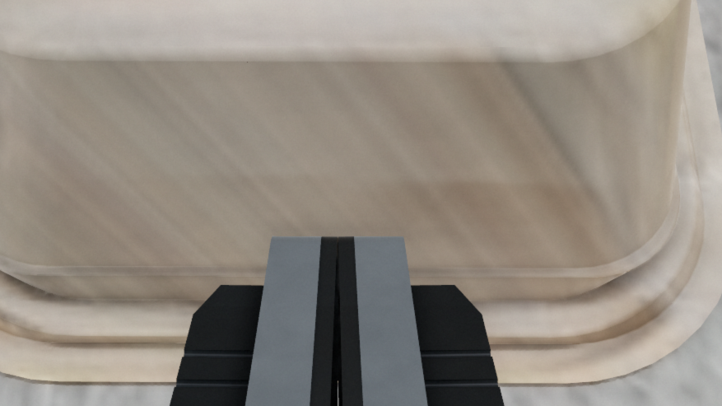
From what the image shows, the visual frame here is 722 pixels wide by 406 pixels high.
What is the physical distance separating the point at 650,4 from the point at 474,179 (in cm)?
2.8

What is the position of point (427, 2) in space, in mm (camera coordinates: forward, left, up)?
(93, -7, 20)

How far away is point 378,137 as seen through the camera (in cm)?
10.3

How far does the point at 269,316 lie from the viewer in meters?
0.083

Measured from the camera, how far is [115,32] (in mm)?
92

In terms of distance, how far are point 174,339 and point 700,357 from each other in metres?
0.075

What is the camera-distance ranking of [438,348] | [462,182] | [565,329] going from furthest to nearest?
[565,329], [462,182], [438,348]

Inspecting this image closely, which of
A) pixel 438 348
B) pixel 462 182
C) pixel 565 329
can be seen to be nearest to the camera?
pixel 438 348

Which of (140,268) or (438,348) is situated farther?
(140,268)

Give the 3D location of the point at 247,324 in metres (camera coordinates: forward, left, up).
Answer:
(0.088, 0.011, -0.011)

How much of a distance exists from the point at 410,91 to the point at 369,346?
0.030 m

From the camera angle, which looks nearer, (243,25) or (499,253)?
(243,25)

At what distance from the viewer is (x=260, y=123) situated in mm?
101

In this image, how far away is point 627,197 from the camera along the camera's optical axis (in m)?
0.117

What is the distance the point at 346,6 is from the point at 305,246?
0.024 metres

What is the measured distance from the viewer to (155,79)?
9.5 cm

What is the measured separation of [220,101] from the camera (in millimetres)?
98

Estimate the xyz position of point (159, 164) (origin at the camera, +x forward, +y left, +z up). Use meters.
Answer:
(0.107, 0.023, 0.004)

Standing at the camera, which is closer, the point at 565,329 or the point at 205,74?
the point at 205,74

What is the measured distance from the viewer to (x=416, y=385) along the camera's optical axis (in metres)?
0.075

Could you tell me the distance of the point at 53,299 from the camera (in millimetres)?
132

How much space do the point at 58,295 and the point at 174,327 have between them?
0.057 ft

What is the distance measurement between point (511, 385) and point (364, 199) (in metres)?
0.039
